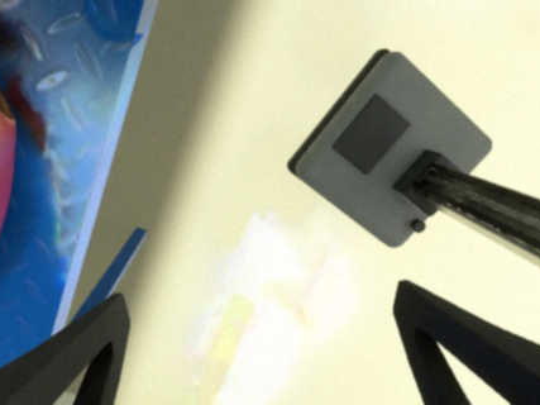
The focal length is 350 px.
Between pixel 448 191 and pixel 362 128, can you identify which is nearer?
pixel 448 191

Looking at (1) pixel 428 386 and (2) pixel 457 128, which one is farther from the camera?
(2) pixel 457 128

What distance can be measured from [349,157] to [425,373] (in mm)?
1018

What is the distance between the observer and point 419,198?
1.061 m

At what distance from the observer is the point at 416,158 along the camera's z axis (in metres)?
1.109

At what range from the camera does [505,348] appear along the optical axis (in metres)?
0.072

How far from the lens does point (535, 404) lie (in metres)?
0.064

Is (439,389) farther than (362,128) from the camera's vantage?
No

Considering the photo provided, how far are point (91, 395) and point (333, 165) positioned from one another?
1041mm

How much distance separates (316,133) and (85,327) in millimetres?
1112

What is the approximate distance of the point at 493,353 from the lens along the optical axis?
2.90 inches

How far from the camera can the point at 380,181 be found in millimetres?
1123

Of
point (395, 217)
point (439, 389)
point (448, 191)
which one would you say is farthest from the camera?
point (395, 217)

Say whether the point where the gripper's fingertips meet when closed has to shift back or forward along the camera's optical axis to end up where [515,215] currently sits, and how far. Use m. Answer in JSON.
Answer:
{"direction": "forward", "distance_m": 0.589}

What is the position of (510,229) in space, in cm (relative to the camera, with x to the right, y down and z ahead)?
(46.4, 5.2, 69.3)

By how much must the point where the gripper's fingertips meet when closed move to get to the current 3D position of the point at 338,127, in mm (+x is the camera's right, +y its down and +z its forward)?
(209, -262, 947)

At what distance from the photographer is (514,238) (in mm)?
690

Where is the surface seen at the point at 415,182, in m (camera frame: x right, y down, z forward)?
(0.425, -0.058, 1.037)

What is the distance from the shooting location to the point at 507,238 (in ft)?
2.311

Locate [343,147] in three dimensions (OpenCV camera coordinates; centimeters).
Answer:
(22.3, -16.9, 106.9)

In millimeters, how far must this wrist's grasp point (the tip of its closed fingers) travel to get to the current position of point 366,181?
1053

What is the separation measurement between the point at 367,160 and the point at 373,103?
0.170 metres

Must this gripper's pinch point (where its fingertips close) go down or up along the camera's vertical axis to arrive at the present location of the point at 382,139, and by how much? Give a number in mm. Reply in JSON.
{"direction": "up", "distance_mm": 224}

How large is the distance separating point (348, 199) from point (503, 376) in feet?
3.541

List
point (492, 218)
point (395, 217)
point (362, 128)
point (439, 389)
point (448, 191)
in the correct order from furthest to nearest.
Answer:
point (395, 217) → point (362, 128) → point (448, 191) → point (492, 218) → point (439, 389)

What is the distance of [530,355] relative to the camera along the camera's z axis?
0.070 m

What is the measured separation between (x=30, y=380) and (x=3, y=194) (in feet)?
0.903
